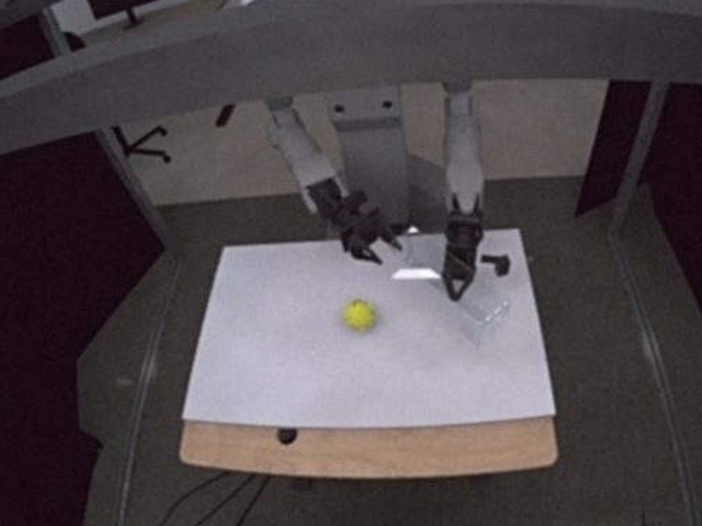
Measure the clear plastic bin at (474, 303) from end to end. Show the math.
Real span ≈ 26.1 cm
Endpoints: (393, 241), (500, 330)
Span in the image = √((500 − 393)² + (330 − 241)²) = 139 px
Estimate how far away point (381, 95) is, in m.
1.046
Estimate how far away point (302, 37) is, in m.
0.262
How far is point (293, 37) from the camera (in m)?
0.261
